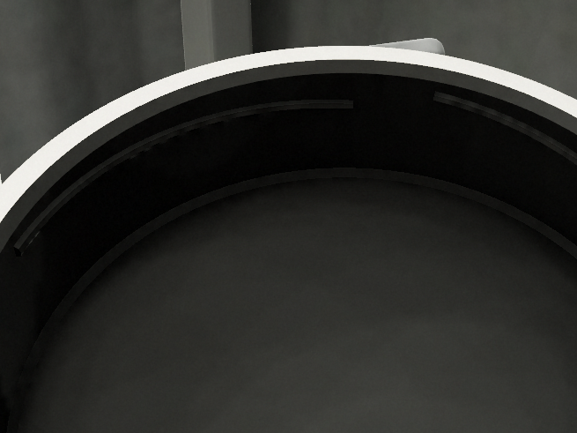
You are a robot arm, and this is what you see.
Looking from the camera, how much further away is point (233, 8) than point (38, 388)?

Estimated 124.7 centimetres.

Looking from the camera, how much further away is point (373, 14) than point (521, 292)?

Estimated 122.4 centimetres.

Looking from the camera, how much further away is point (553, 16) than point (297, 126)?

Estimated 98.4 centimetres.

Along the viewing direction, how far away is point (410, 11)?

126.0 centimetres or so.

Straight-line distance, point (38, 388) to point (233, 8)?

Roughly 128.2 centimetres.

